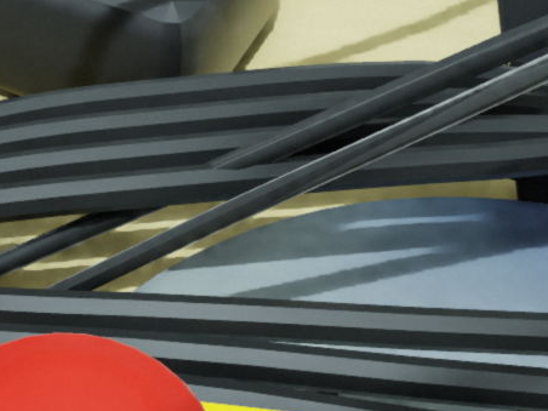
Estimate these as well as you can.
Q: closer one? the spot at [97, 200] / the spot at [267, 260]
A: the spot at [97, 200]
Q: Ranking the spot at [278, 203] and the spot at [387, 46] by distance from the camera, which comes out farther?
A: the spot at [387, 46]
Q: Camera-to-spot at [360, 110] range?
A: 253 mm
